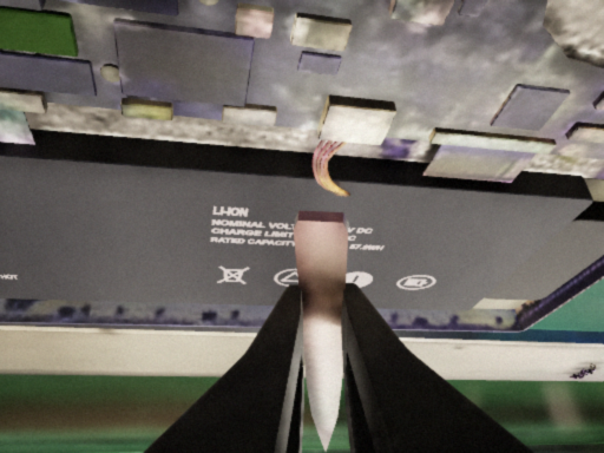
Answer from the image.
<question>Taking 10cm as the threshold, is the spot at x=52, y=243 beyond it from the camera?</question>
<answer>Yep.</answer>
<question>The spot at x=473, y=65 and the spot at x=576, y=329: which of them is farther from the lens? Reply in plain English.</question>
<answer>Probably the spot at x=576, y=329.</answer>
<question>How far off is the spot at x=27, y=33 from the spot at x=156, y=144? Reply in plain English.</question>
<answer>4.1cm or so.</answer>
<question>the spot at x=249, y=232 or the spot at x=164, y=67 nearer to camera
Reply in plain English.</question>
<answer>Should be the spot at x=164, y=67.</answer>
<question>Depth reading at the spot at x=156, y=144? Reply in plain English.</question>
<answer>Somewhere near 13.7cm.</answer>
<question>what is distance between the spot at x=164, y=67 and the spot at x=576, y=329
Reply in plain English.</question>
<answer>Around 31.1cm.</answer>
